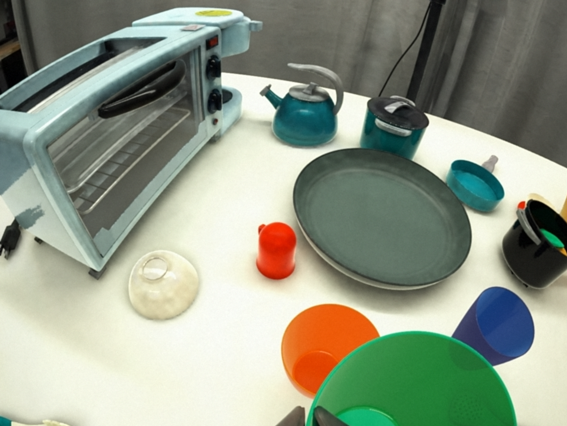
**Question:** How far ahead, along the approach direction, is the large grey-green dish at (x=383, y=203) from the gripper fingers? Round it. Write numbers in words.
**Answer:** Thirty-six centimetres

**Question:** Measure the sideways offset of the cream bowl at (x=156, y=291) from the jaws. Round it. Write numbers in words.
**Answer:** Fifteen centimetres left

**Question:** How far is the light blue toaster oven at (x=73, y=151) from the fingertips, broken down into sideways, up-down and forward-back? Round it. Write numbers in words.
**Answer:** Twenty centimetres left / eight centimetres up / sixteen centimetres forward

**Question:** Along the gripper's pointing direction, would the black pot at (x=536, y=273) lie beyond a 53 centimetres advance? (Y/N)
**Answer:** N

